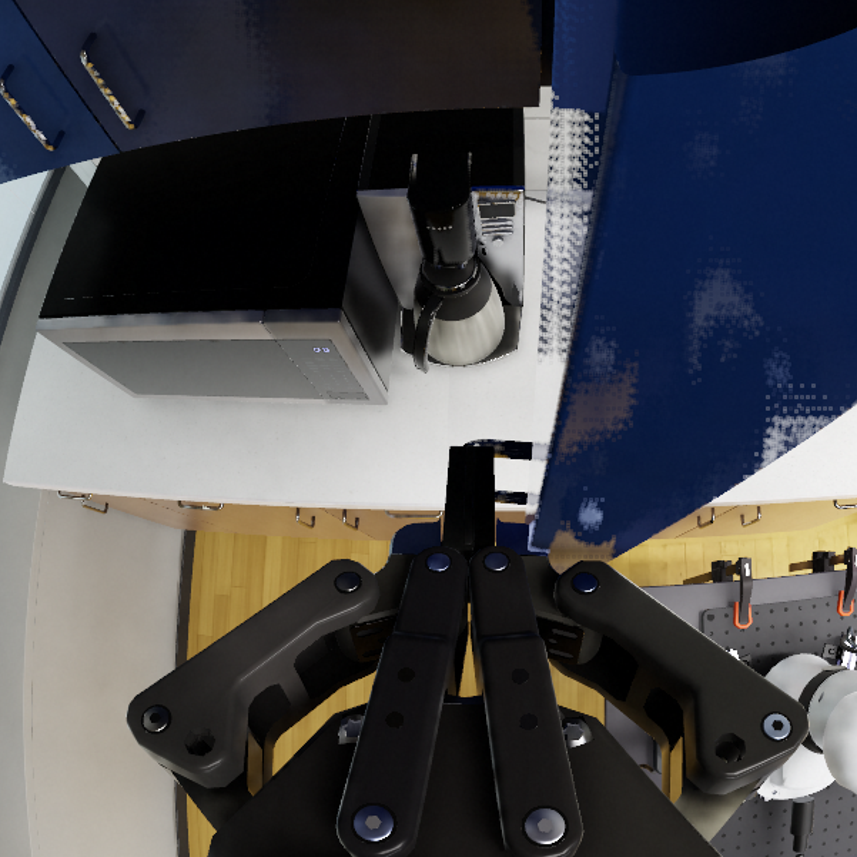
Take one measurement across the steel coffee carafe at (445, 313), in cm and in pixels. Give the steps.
Physical span ≈ 14.1 cm
Endpoints: (414, 319), (501, 305)
Apparent span = √((501 - 414)² + (319 - 305)²) = 88 px
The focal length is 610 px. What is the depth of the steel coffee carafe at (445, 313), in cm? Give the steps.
Distance from the camera = focal length · physical span / apparent span = 610 · 14.1 / 88 = 97.7 cm
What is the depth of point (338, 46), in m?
0.434
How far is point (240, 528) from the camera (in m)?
1.600
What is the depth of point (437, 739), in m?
0.091
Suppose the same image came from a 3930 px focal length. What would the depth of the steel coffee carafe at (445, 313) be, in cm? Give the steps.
Distance from the camera = focal length · physical span / apparent span = 3930 · 14.1 / 88 = 629.7 cm
